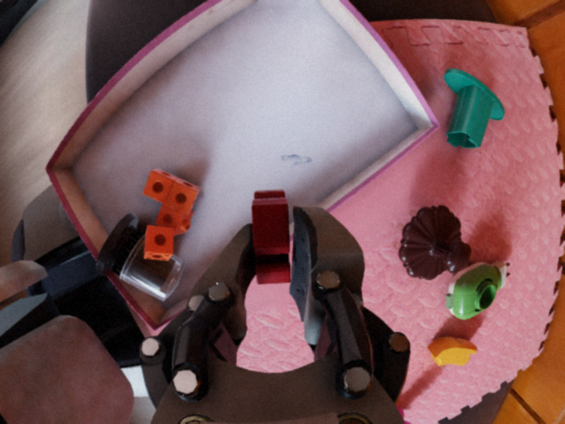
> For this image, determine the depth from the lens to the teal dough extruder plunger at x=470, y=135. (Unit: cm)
16.0
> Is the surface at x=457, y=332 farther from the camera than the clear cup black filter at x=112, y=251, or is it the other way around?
surface at x=457, y=332
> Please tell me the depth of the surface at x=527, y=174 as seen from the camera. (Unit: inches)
7.8
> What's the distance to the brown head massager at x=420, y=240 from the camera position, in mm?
177
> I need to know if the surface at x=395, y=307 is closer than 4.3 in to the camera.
nope
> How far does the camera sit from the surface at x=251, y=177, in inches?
7.8
